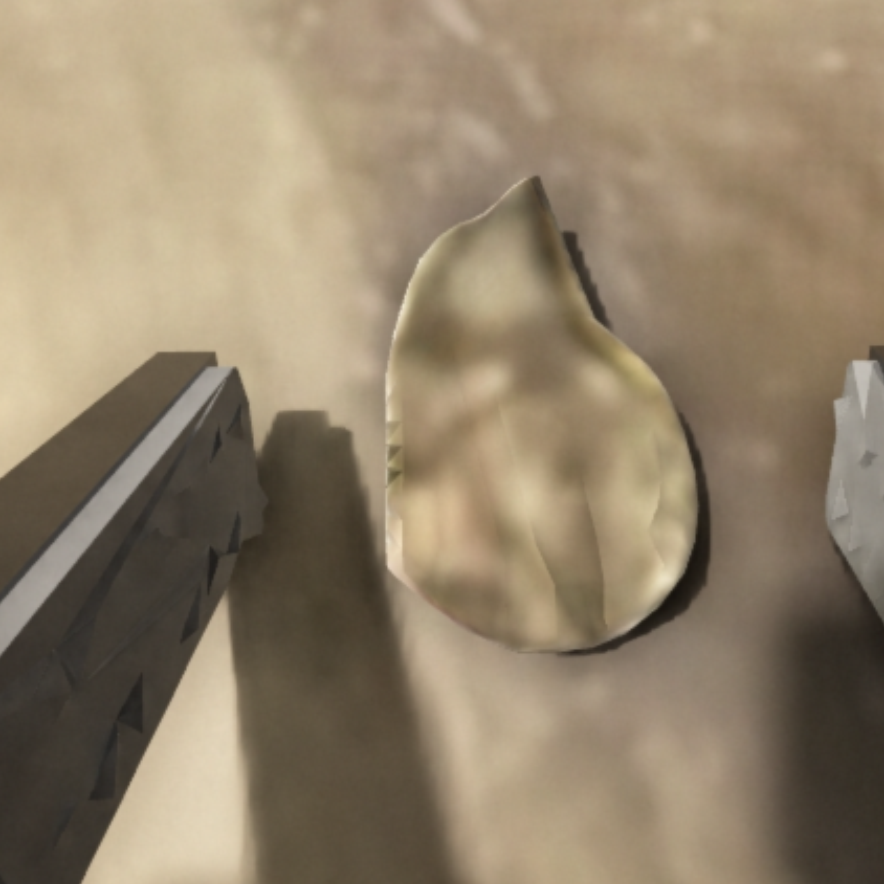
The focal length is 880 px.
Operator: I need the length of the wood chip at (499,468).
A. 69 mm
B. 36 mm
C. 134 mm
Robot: B
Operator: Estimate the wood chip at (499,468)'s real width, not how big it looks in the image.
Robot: 24 mm
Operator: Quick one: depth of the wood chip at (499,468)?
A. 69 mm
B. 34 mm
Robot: A
